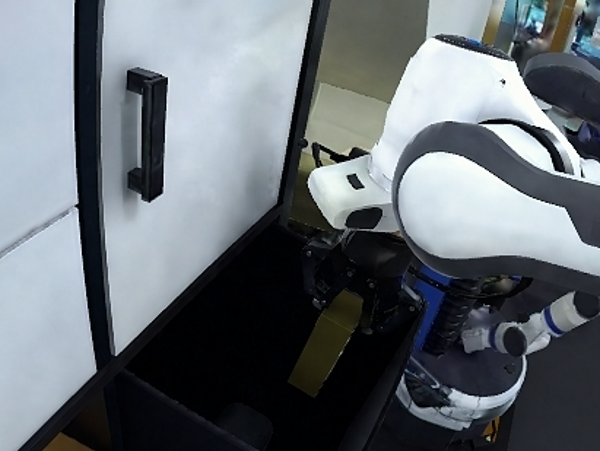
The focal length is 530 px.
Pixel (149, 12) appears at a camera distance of 31 centimetres.
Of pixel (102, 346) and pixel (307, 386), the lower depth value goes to pixel (102, 346).
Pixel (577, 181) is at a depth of 27 centimetres.
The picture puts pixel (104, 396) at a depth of 43 centimetres.
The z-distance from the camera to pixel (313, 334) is 58 centimetres.
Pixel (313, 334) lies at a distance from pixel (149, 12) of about 39 centimetres.
